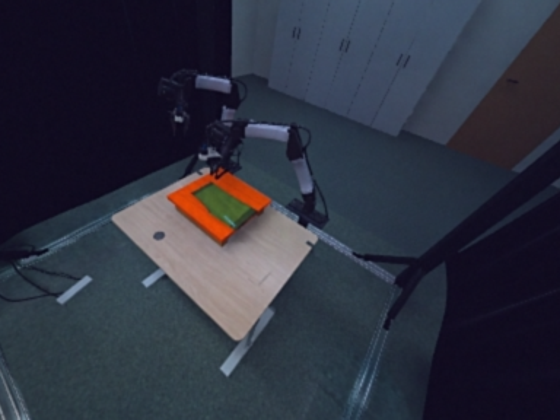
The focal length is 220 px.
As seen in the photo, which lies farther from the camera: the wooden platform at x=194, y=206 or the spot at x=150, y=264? spot at x=150, y=264
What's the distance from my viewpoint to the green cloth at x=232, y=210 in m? 0.97
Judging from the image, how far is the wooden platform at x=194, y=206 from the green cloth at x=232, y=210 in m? 0.17
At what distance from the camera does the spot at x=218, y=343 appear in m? 1.24
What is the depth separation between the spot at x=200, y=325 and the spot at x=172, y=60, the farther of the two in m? 0.49
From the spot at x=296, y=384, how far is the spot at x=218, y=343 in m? 0.48
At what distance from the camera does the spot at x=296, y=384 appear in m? 1.20
